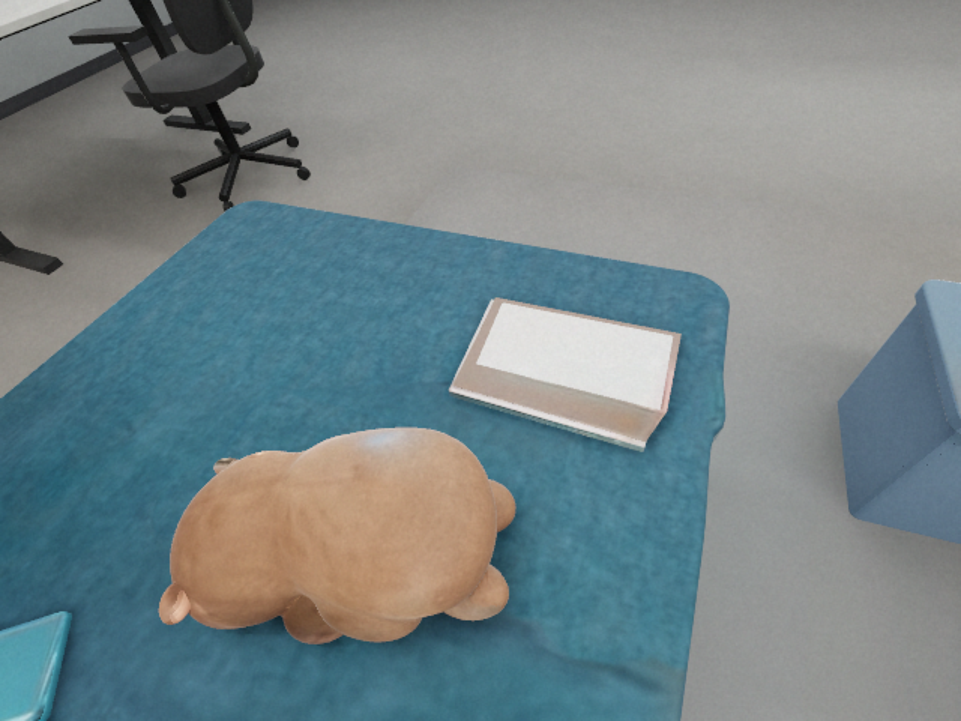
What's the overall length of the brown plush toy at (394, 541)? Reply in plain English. Based on the photo, the length of the brown plush toy at (394, 541) is estimated at 21.0 cm.
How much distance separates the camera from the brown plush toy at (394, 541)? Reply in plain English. Relative to the camera, the brown plush toy at (394, 541) sits at a depth of 27.2 cm.
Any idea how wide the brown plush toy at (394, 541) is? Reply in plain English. In reality, the brown plush toy at (394, 541) is 12.2 cm wide.
